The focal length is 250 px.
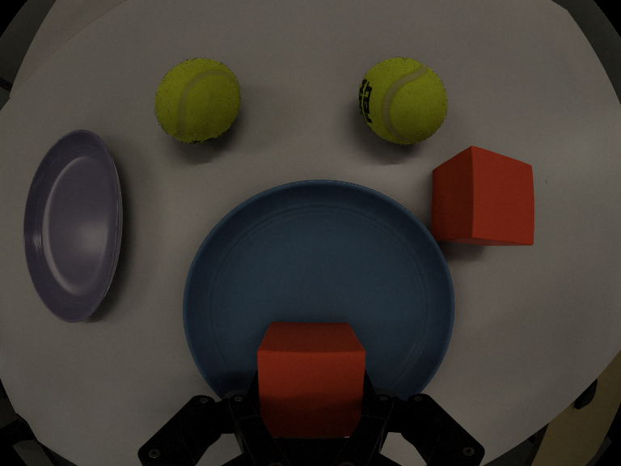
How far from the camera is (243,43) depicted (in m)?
0.198

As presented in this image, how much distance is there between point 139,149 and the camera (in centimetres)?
19.6

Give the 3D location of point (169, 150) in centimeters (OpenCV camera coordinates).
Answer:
(-12.7, -7.4, 19.5)

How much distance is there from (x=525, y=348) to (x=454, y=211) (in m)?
0.202

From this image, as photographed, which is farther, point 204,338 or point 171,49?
point 171,49

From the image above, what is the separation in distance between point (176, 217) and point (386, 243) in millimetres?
172

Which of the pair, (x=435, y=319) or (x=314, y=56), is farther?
(x=314, y=56)

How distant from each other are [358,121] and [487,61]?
0.201 metres

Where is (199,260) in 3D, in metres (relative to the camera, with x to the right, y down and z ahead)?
(-0.078, 0.019, 0.164)

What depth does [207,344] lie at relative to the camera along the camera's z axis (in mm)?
174

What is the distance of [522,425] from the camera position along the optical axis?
182 mm

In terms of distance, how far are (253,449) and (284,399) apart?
0.051m

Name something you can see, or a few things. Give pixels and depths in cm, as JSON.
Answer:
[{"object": "yellow tennis ball", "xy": [201, 110], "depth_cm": 14.1}, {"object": "orange cube", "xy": [478, 196], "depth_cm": 13.1}, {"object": "purple plate", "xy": [88, 255], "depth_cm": 18.6}]

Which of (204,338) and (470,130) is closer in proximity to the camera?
(204,338)

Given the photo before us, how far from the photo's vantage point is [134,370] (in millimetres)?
189

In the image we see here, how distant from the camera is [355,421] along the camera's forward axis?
120mm

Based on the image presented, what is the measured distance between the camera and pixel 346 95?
0.195 meters

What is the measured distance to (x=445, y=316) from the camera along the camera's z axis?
0.540 feet
